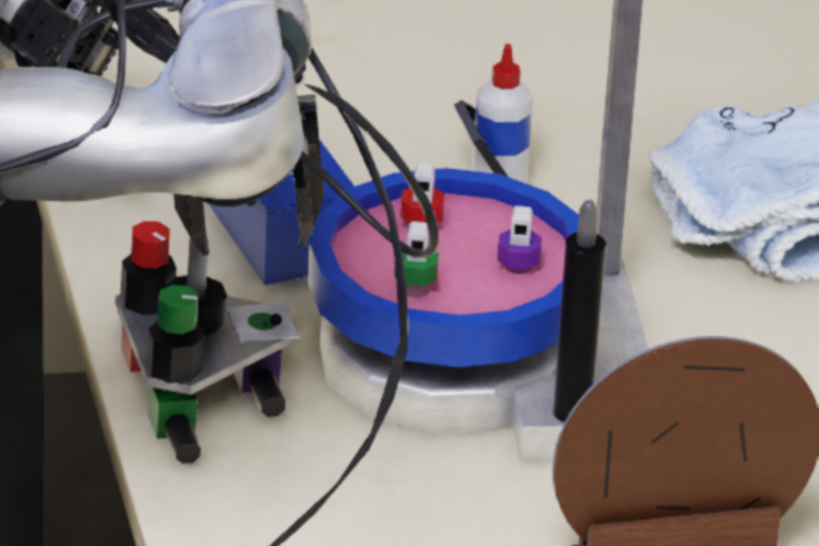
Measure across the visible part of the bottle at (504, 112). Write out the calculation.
True span ≈ 4.6 cm
Opposite edges: (455, 109), (532, 114)
Span in pixels = √((532 - 455)² + (114 - 109)²) = 77 px
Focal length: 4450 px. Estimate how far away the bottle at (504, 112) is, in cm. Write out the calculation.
Distance = focal length × true span / span in pixels = 4450 × 4.6 / 77 = 265.8 cm
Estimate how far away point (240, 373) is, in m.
2.52
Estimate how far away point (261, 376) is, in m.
2.51
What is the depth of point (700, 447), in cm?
234.7
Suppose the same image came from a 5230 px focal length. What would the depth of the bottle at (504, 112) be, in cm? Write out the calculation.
Distance = focal length × true span / span in pixels = 5230 × 4.6 / 77 = 312.4 cm
